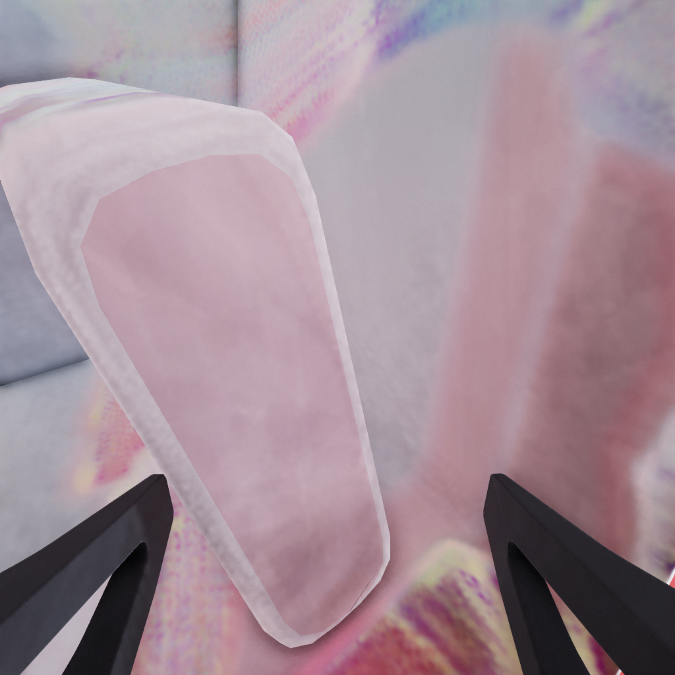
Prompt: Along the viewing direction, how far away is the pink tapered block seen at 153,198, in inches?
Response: 2.5

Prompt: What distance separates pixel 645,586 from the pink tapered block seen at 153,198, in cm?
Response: 9.0

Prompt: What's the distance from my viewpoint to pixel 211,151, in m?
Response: 0.067

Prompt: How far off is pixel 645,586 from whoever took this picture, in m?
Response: 0.062

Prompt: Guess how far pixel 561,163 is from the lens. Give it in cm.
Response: 10.1

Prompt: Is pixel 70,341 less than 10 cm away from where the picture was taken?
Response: no

